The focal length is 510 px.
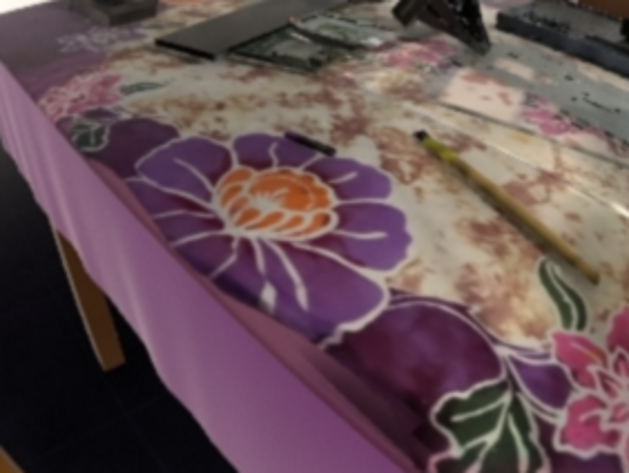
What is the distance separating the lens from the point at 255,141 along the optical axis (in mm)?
344

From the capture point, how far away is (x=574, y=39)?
50.9cm

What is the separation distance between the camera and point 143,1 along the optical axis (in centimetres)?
53.0

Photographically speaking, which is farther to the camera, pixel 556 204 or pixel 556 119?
pixel 556 119

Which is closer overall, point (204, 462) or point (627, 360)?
point (627, 360)

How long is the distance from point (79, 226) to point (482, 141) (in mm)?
351

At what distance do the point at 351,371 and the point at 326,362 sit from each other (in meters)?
0.011

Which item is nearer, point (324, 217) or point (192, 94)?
point (324, 217)

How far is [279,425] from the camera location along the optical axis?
249 mm

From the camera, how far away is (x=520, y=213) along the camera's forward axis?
282 millimetres

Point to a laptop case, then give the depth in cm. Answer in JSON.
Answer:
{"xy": [598, 34], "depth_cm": 55.4}

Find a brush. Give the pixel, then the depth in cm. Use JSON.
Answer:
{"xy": [431, 143], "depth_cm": 34.3}

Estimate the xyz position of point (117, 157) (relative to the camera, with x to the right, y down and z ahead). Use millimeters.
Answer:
(-131, -51, 320)

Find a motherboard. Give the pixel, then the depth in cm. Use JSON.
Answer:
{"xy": [304, 45], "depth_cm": 47.0}

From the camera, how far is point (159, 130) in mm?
349

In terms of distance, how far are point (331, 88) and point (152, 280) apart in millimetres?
219

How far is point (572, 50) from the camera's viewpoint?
0.520m

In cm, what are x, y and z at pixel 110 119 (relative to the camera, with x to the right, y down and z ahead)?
(-15.4, -8.6, 35.9)

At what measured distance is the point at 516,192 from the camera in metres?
0.313

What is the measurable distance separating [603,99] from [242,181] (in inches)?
14.33
